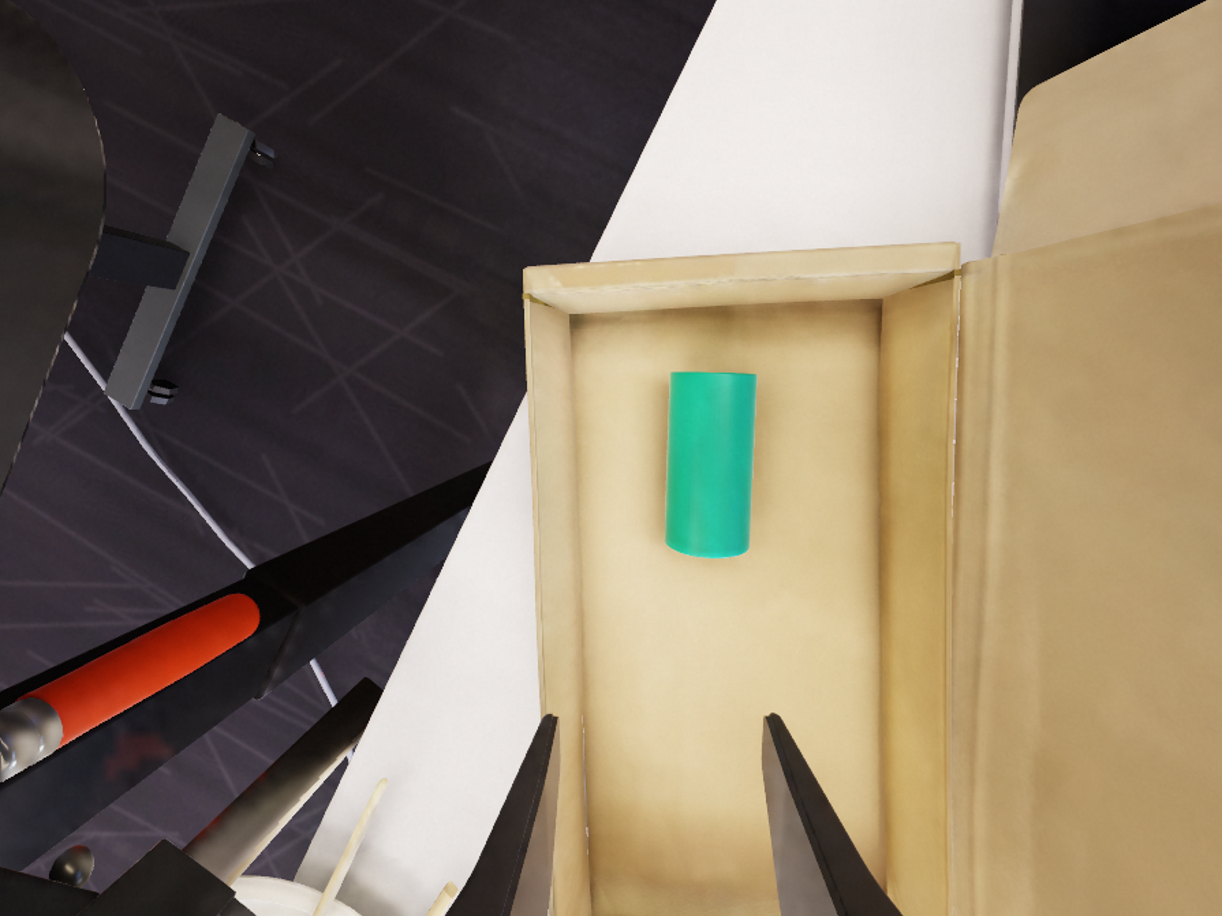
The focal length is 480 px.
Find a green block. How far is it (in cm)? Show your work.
Position in the image: (725, 404)
Edge pixels: (707, 558), (713, 372)
Size in pixels = sqrt((713 - 707)^2 + (558 - 372)^2) = 186 px
Physical size: about 5.9 cm
Distance from the camera = focal length * physical size / size in pixels = 480 * 5.9 / 186 = 15.2 cm
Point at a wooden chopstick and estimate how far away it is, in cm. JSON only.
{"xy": [339, 877], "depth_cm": 18.3}
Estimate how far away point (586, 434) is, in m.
0.183
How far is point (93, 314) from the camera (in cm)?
103.1
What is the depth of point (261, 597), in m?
0.305
